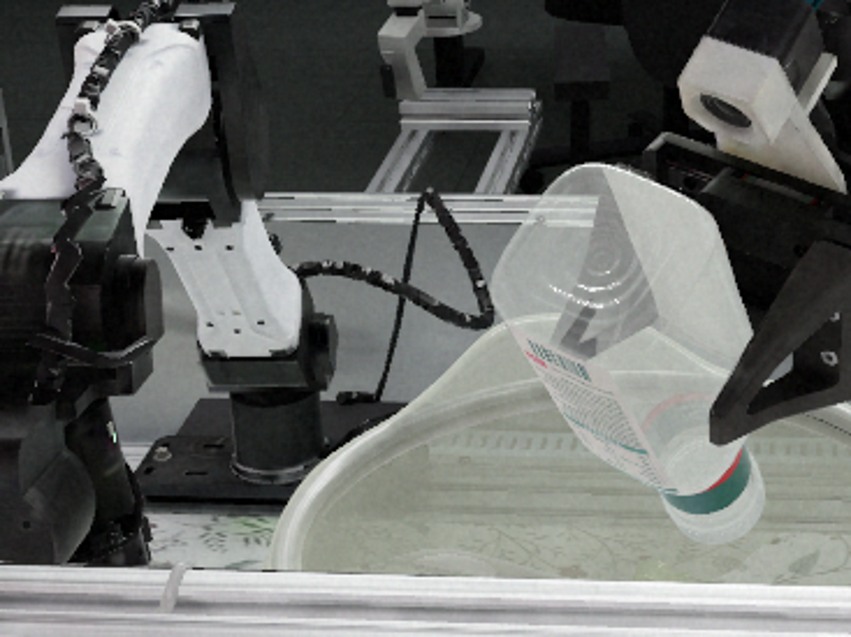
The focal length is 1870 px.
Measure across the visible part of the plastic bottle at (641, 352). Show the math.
Real size ≈ 7.3 cm
Opposite edges: (559, 406), (737, 291)
Size in the image = √((737 - 559)² + (406 - 291)²) = 212 px
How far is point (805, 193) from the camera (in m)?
0.689
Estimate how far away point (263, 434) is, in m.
1.272
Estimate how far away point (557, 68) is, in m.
2.447
